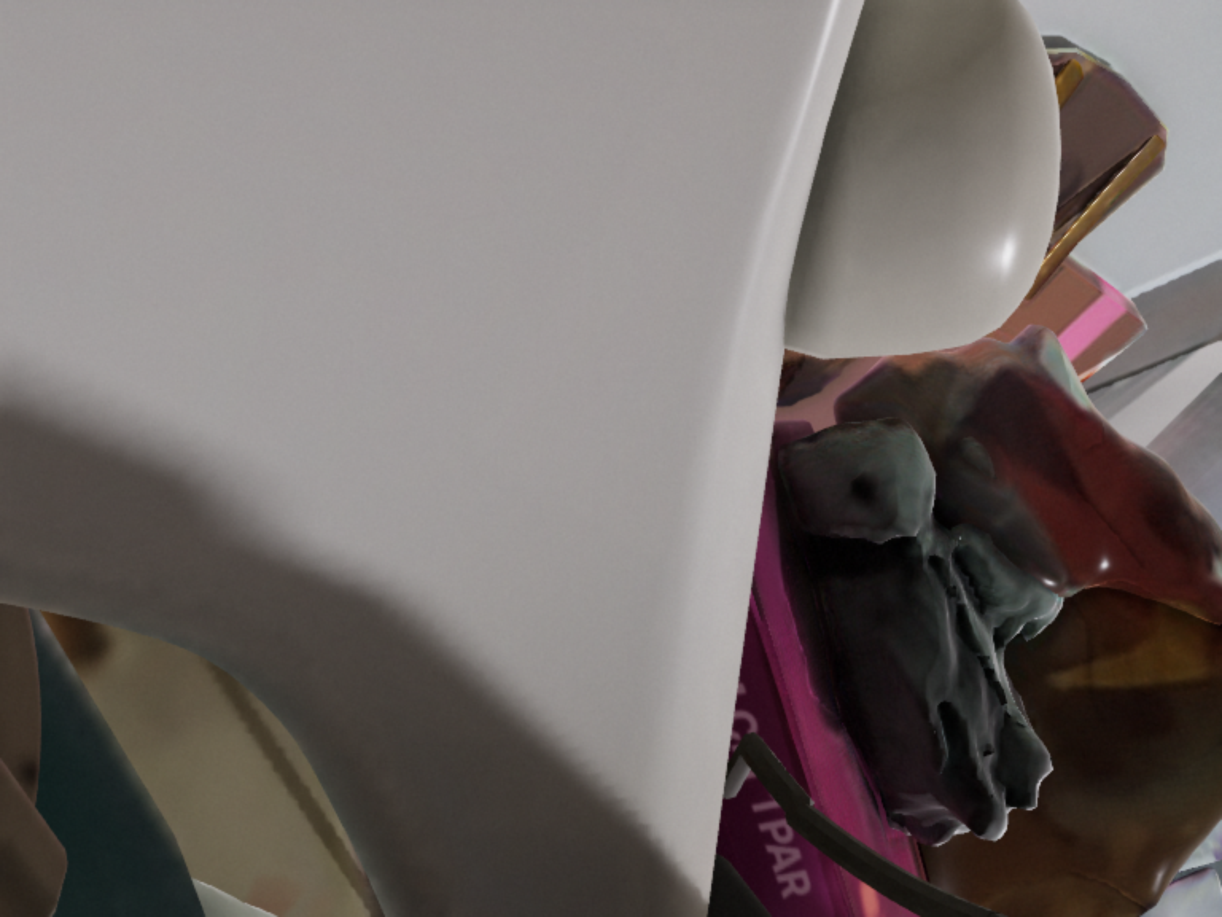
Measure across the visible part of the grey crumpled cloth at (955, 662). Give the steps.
True span ≈ 15.5 cm
Edges: (888, 417), (1003, 833)
Span in the image = √((1003 - 888)² + (833 - 417)²) = 432 px
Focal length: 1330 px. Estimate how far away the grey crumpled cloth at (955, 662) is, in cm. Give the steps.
Depth = focal length · true span / span in the image = 1330 · 15.5 / 432 = 47.7 cm
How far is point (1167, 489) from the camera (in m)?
0.506
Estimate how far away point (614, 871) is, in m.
0.056
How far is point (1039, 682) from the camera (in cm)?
54.8
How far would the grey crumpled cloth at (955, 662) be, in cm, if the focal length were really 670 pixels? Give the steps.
Depth = focal length · true span / span in the image = 670 · 15.5 / 432 = 24.0 cm
